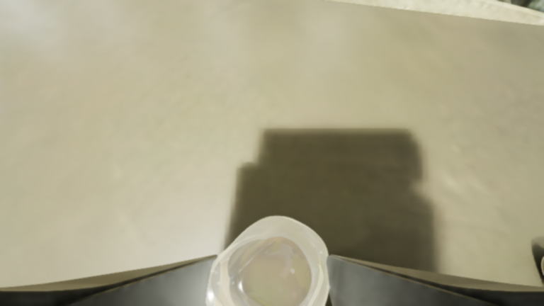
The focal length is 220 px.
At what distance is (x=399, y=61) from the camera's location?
181 millimetres

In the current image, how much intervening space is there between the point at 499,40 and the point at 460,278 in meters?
0.26

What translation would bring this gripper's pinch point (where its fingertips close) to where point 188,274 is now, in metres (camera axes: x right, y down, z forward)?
(-0.022, -0.015, -0.034)

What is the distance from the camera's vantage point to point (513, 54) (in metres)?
0.19

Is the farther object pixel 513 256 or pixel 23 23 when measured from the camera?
pixel 23 23

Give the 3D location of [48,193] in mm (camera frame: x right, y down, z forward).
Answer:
(-135, 24, 132)

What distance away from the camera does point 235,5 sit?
212 mm

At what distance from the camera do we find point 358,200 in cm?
13.2

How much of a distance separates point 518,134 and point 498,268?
0.10 meters

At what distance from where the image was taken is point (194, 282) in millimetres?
60

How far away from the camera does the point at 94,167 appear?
13.9 centimetres

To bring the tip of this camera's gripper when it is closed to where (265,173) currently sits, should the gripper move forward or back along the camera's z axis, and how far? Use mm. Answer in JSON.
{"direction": "forward", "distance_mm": 48}

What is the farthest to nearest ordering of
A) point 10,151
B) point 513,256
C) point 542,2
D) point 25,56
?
1. point 542,2
2. point 25,56
3. point 10,151
4. point 513,256

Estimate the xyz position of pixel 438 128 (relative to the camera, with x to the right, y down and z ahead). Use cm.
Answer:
(11.7, -1.7, 15.4)

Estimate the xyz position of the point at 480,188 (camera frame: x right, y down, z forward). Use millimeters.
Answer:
(129, 22, 135)

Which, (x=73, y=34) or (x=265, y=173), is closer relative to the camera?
(x=265, y=173)

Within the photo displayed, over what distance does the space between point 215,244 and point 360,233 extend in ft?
0.27

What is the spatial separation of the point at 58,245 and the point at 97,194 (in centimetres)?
3.1

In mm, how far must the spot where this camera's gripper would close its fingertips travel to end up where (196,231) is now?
54

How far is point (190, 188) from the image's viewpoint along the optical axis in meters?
0.13

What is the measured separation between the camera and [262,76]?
0.17 metres

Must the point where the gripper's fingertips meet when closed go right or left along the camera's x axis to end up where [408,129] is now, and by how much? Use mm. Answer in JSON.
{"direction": "right", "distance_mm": 95}

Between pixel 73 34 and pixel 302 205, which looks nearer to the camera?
pixel 302 205

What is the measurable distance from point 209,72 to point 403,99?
0.496ft

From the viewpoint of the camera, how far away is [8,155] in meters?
0.14

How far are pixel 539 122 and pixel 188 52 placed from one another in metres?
0.27

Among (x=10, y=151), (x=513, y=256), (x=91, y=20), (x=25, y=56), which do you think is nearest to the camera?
(x=513, y=256)
